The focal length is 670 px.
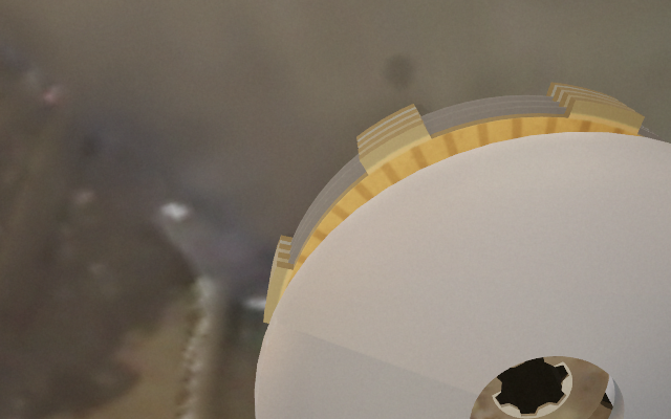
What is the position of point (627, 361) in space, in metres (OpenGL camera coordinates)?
(0.058, -0.030, -0.133)

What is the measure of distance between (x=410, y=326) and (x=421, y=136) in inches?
1.60

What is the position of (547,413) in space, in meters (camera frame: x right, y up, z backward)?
(0.048, -0.046, -0.152)

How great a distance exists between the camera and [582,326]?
13.0cm

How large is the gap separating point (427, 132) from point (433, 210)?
28mm

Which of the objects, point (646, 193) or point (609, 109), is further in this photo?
point (609, 109)

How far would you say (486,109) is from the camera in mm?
148

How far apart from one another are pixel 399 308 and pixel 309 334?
18mm

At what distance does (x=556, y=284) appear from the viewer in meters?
0.126

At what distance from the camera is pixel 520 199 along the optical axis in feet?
0.391

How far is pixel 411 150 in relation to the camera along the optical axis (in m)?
0.144

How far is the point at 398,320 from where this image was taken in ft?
0.423

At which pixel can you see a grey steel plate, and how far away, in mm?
(441, 127), 145 mm

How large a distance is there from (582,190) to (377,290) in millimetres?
41

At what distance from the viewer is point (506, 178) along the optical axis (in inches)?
4.62

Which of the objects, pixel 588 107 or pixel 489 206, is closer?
pixel 489 206

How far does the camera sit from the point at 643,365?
134mm
